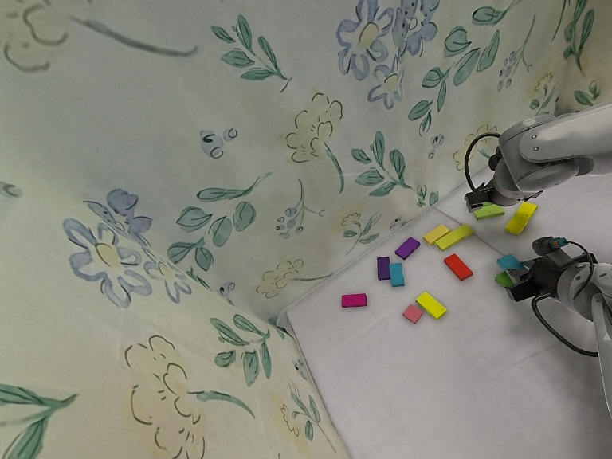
depth of the flat purple block near (408, 250)
[centimeters] Answer in JSON.

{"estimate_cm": 73.7}

Can you tell if the dark purple block near (383, 268) is closer to the camera than the yellow block near (436, 312)? Answer in JSON.

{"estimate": false}

Which is further into the scene, the spot at pixel (220, 437) or the long yellow-green block near (456, 238)? Answer in JSON.

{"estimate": "long yellow-green block near (456, 238)"}

At what distance from the camera does the spot at pixel (29, 45) appear? [centimeters] Answer in JSON.

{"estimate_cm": 31.3}

